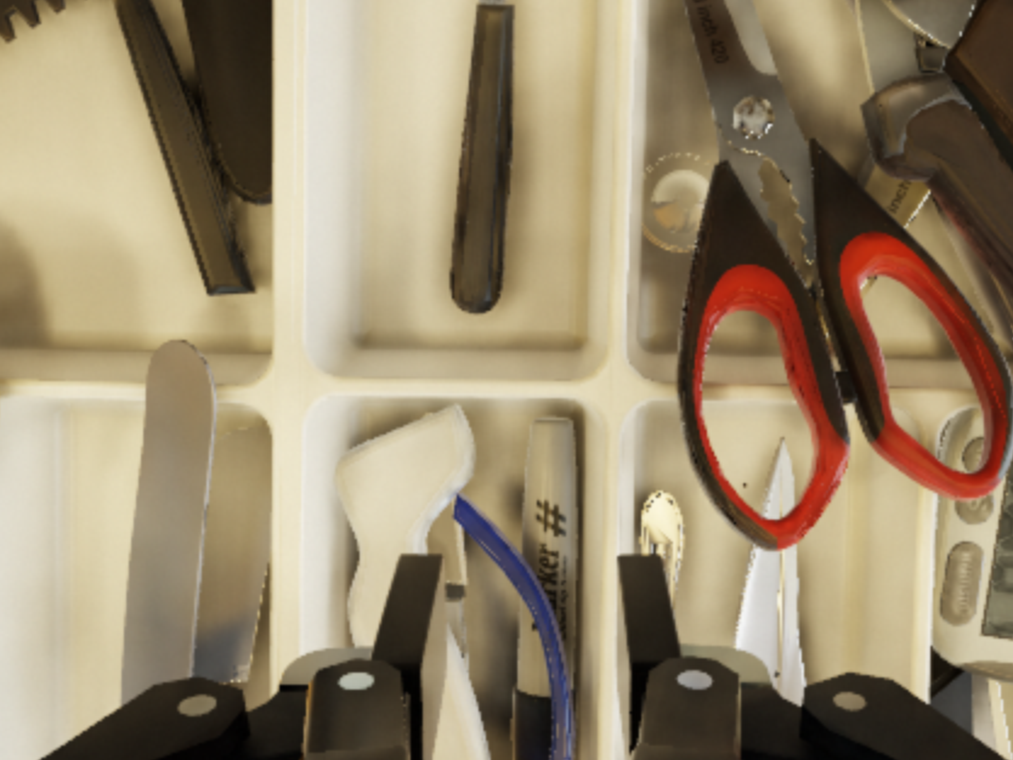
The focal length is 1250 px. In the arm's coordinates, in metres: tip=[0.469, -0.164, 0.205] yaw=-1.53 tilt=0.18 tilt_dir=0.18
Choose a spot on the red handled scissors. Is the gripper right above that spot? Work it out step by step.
Red handled scissors: at (841, 251)
Going straight down, the gripper lands at: (559, 434)
Offset right in the picture ≈ 0.081 m
Offset up in the picture ≈ 0.058 m
Picture right, in the arm's axes = (cos(yaw), sin(yaw)) = (cos(-1.53), sin(-1.53)) = (0.041, -0.999)
Picture up, in the arm's axes = (-sin(yaw), cos(yaw)) = (0.999, 0.041)
Move = offset right × picture right + offset up × picture up = 0.081 × (0.041, -0.999) + 0.058 × (0.999, 0.041) = (0.061, -0.079) m
New position = tip + move = (0.469, -0.164) + (0.061, -0.079) = (0.530, -0.243) m
Length of the move = √(0.061² + (-0.079)²) = 0.100 m
Lined up (within 0.02 m)? 0.100 ≥ 0.02, so no
